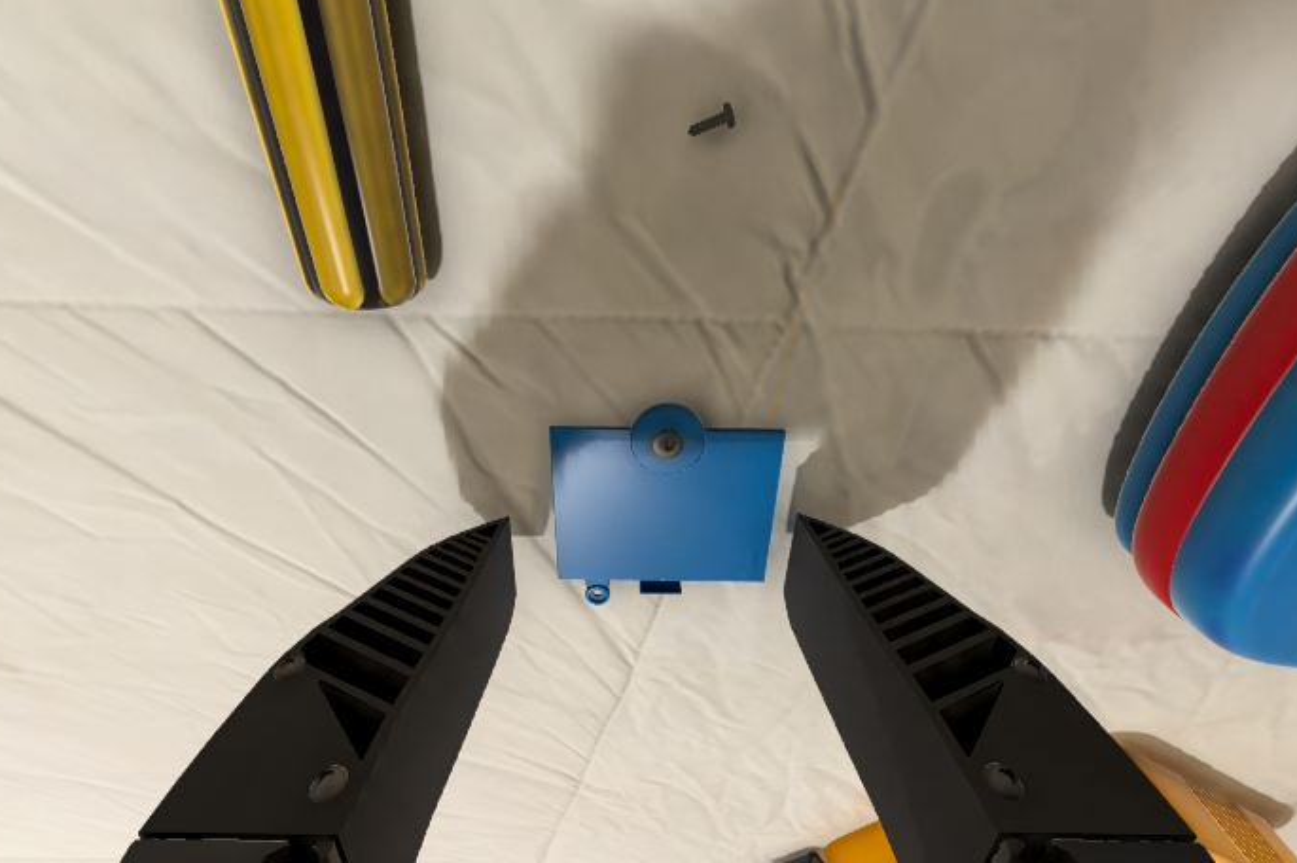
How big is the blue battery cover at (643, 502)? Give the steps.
Physical size ≈ 5.6 cm
Edges: (553, 508), (776, 495)
Apparent size = sqrt((776 - 553)^2 + (508 - 495)^2) = 223 px
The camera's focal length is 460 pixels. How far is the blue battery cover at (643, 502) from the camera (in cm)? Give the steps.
Depth = focal length * physical size / apparent size = 460 * 5.6 / 223 = 11.6 cm
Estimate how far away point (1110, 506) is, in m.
0.123
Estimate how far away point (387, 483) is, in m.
0.118
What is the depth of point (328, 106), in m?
0.063
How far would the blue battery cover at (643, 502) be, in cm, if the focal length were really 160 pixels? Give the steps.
Depth = focal length * physical size / apparent size = 160 * 5.6 / 223 = 4.0 cm
